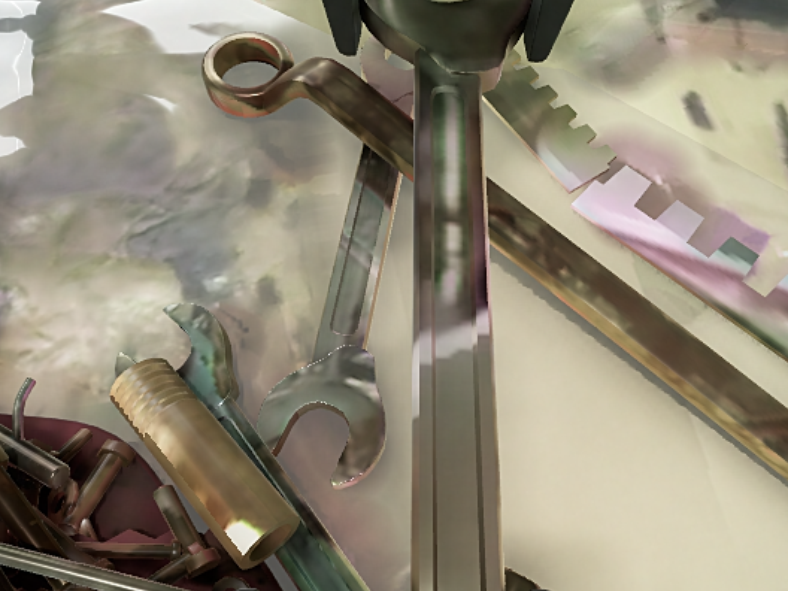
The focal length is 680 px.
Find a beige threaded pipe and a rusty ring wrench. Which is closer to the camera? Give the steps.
Beige threaded pipe: pixel (209, 476), depth: about 15.0 cm
Rusty ring wrench: pixel (551, 261), depth: about 18.2 cm
Compare the depths: 15.0 < 18.2
Closer to the camera: beige threaded pipe
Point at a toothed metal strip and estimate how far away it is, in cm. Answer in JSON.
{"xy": [541, 139], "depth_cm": 21.6}
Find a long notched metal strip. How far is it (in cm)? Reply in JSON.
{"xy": [611, 212], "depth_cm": 20.5}
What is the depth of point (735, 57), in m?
0.23
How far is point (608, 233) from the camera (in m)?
0.20
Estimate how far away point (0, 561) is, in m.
0.13
